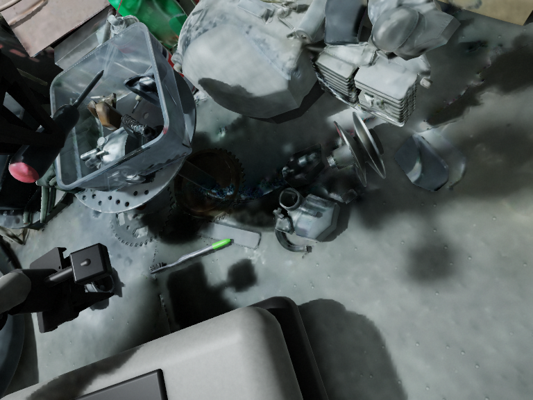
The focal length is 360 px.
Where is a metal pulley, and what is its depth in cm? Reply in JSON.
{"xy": [355, 154], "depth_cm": 50.2}
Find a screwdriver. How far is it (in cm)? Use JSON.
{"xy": [30, 157], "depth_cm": 28.9}
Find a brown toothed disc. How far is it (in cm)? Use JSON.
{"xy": [209, 187], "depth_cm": 68.0}
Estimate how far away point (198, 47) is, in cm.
54.0
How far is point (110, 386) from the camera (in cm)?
43.4
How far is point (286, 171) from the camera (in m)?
0.591
